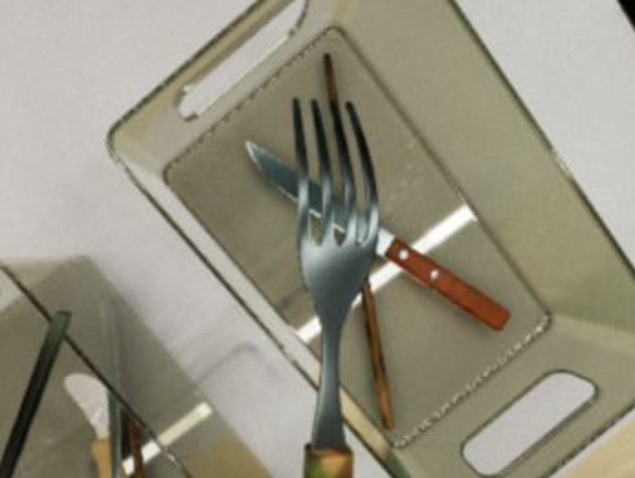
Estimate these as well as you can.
Which one is more in the foreground, the utensil at (89, 403) or the spot at (329, 368)? the spot at (329, 368)
Hey, which is nearer the camera, the spot at (342, 451) or the brown wooden chopstick at (378, 355)? the spot at (342, 451)
From the camera's point of view, is the knife at (443, 287) more than 0.11 m away? yep
hey which is further back, the spot at (351, 236) or the spot at (595, 458) the spot at (595, 458)
If I'm looking through this camera, how far away is the spot at (362, 298)? approximately 0.224 m
Would the spot at (386, 238) be farther from the viewpoint than the spot at (355, 238)? yep
Calculate the distance from the brown wooden chopstick at (378, 355) to the utensil at (89, 403). approximately 0.194 m
